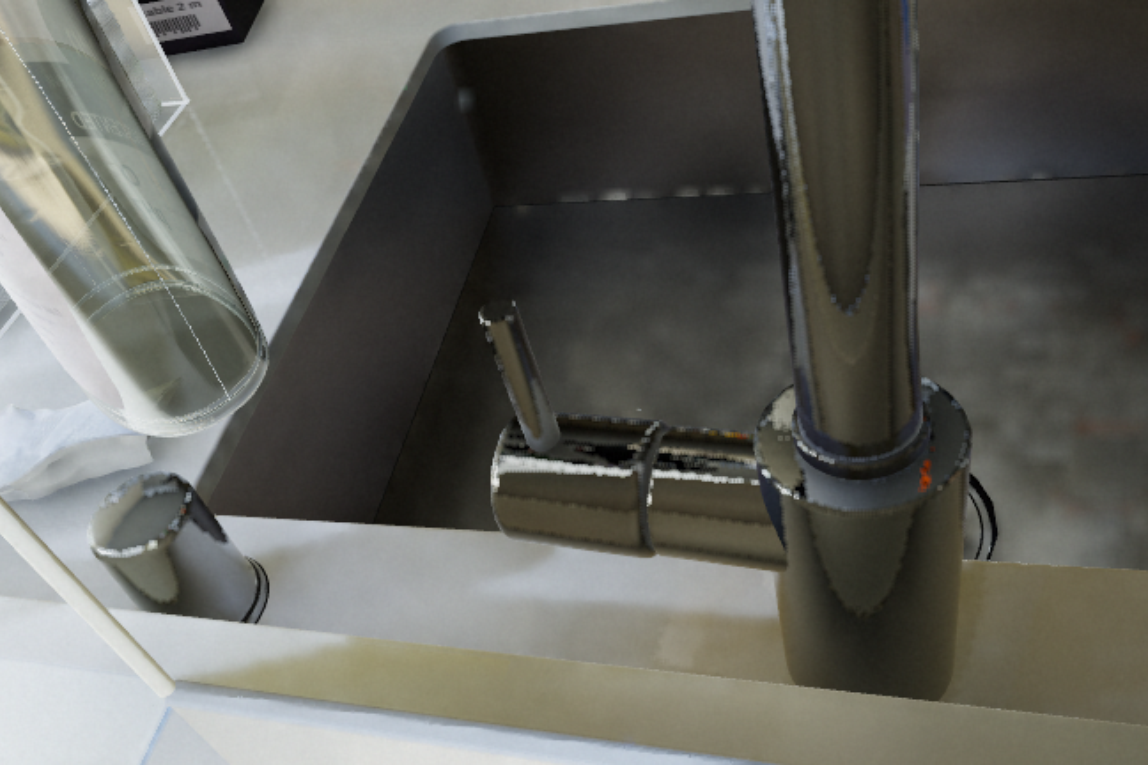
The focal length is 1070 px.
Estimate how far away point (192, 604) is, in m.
0.394
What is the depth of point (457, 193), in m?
0.774
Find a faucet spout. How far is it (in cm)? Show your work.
Location: (867, 344)
Endpoints: (778, 241), (919, 236)
Span in the image = √((919 - 778)² + (241 - 236)²) = 141 px
True span ≈ 2.8 cm
Depth = focal length · true span / span in the image = 1070 · 2.8 / 141 = 21.2 cm
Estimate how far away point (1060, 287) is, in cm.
64.8
